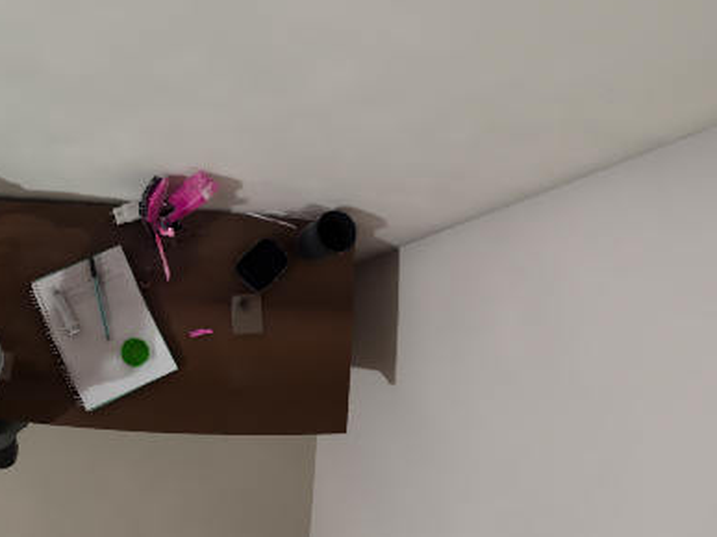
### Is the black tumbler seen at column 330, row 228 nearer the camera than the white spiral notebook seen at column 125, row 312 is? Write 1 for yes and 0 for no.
0

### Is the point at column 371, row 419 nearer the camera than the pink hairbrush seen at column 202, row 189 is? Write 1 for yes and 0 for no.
0

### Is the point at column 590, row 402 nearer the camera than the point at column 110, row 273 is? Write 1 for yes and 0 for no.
1

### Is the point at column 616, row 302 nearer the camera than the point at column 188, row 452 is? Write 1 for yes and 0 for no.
1

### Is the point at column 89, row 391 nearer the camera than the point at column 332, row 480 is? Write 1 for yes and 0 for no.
1

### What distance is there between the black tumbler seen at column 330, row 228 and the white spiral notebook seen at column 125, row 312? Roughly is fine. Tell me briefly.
Close to 46 cm.

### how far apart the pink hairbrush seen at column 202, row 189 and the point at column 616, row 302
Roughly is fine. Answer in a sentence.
The distance is about 69 cm.

